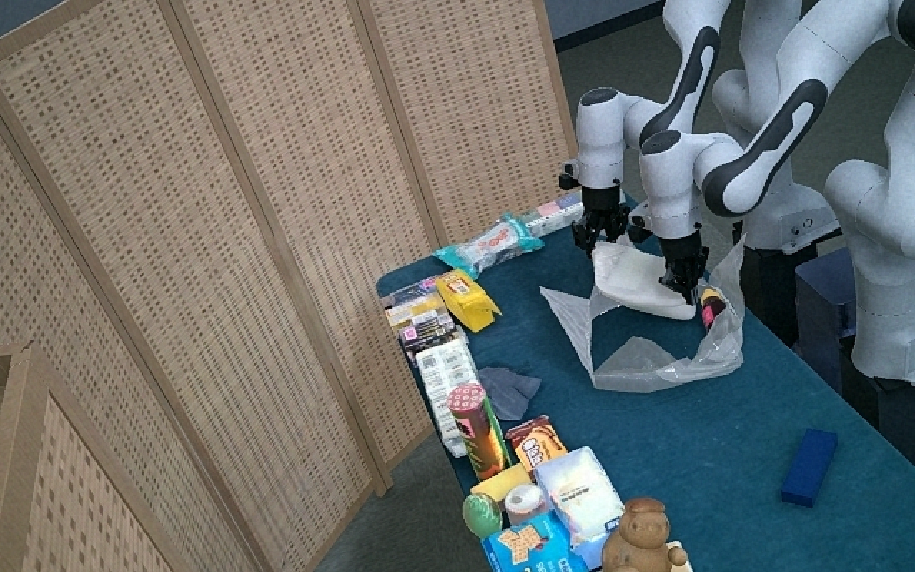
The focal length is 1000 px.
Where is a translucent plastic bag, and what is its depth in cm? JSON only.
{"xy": [656, 368], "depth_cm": 195.6}
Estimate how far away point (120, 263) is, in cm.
221.7
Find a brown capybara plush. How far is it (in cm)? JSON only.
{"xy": [652, 551], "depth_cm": 154.9}
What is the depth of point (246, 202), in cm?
252.1
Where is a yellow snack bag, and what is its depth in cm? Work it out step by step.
Position in the image: (462, 299)
Edges: (445, 274), (487, 325)
Apparent span = √((487 − 445)² + (325 − 274)²) = 66 px
True span ≈ 16.4 cm
Distance = focal length × true span / apparent span = 1000 × 16.4 / 66 = 248.5 cm
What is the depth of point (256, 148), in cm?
251.4
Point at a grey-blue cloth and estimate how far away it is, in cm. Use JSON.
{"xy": [511, 396], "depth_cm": 206.7}
